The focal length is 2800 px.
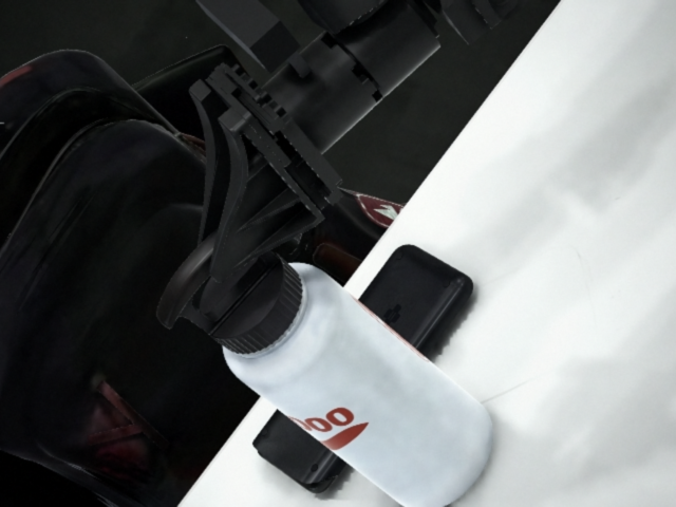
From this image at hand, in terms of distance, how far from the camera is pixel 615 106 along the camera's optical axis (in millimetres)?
2049

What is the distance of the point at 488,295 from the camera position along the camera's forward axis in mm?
2026

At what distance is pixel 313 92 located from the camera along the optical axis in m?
1.741

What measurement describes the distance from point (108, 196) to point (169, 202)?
5.3 cm

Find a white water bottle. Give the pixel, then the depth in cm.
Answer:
[372,401], 185.6 cm

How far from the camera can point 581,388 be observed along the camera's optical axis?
75.95 inches

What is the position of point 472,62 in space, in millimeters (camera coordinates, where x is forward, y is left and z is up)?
(3287, -158, 224)

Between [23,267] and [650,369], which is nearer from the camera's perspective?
[650,369]

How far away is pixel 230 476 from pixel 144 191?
225mm

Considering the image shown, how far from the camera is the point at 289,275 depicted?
1.808 meters

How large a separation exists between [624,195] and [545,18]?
127.6cm

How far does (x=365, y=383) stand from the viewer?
1.847 meters

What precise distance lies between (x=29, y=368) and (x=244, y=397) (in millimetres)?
172

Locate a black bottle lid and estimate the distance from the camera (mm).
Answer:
[274, 283], 1801 mm

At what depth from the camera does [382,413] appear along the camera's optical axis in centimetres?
186.6

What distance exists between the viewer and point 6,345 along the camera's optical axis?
207.8cm

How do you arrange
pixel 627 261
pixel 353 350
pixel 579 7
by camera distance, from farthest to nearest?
pixel 579 7, pixel 627 261, pixel 353 350

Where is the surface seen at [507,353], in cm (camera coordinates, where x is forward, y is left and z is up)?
(198.6, -12.0, -7.1)

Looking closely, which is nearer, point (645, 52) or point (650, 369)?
point (650, 369)
